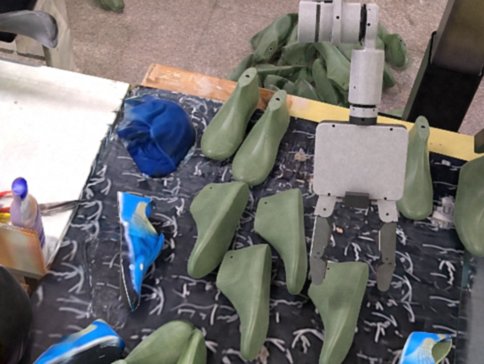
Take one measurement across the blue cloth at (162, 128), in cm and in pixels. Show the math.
Actual size ≈ 16.2 cm
Edges: (127, 150), (187, 113)
Apparent size = √((187 - 127)² + (150 - 113)²) = 70 px
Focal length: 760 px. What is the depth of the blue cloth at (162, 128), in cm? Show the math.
Depth = focal length · actual size / apparent size = 760 · 16.2 / 70 = 175.9 cm
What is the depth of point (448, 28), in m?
1.816
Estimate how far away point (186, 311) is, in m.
1.463
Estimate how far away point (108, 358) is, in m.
1.344
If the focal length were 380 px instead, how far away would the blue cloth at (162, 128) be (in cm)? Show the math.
Depth = focal length · actual size / apparent size = 380 · 16.2 / 70 = 87.9 cm
